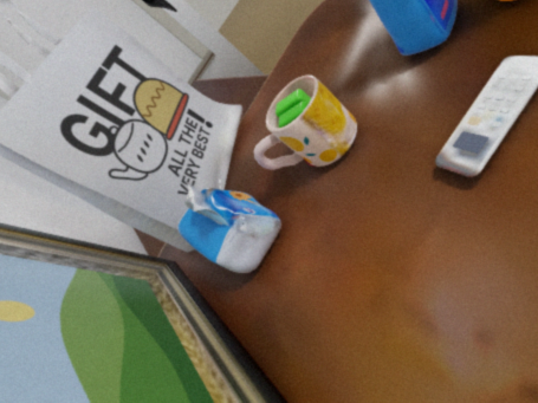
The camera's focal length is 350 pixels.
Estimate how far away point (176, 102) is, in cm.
67.6
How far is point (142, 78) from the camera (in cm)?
63.3
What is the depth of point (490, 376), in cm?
25.4
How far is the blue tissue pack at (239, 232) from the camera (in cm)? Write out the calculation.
Real span ≈ 12.8 cm
Opposite edges: (186, 206), (269, 247)
Span in the image = √((269 - 186)² + (247 - 206)²) = 93 px
Depth = focal length · real span / span in the image = 350 · 12.8 / 93 = 48.2 cm
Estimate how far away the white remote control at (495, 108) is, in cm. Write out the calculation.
Real span ≈ 14.1 cm
Opposite edges: (454, 171), (531, 56)
Span in the image = √((531 - 454)² + (171 - 56)²) = 138 px
Depth = focal length · real span / span in the image = 350 · 14.1 / 138 = 35.8 cm
